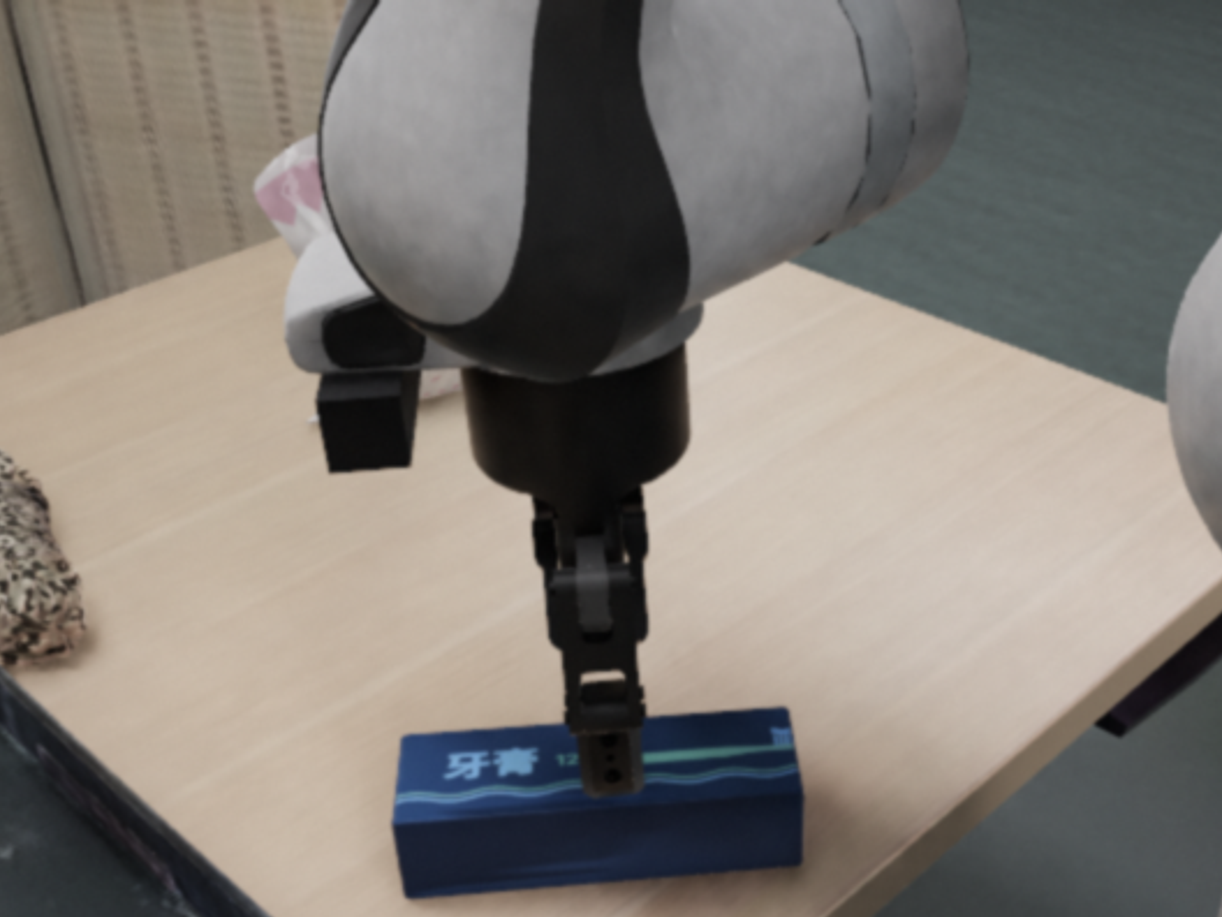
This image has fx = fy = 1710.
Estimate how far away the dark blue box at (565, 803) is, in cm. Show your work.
Physical size ≈ 15.4 cm
Endpoints: (391, 818), (802, 783)
Size in pixels = √((802 - 391)² + (818 - 783)²) = 412 px
Depth = focal length · physical size / size in pixels = 1710 · 15.4 / 412 = 63.9 cm
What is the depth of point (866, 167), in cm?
43.8
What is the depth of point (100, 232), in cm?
148.1
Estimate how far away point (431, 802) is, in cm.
64.5
